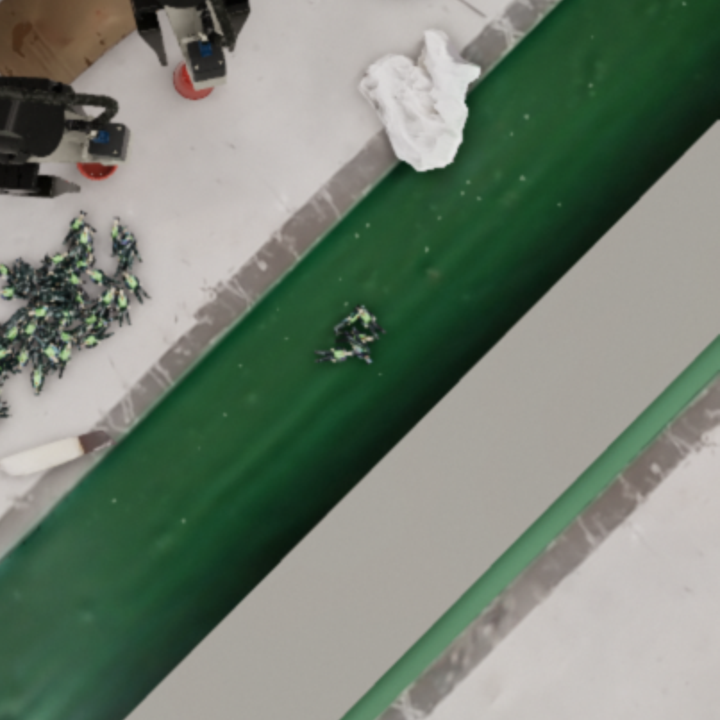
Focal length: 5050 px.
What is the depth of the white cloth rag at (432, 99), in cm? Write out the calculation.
Actual size ~ 10.0 cm
Edge pixels: (385, 128), (480, 70)
Apparent size = sqrt((480 - 385)**2 + (128 - 70)**2) = 111 px
Distance = focal length * actual size / apparent size = 5050 * 10.0 / 111 = 455.0 cm
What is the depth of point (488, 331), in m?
4.530
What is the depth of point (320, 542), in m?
3.331
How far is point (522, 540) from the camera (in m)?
4.505
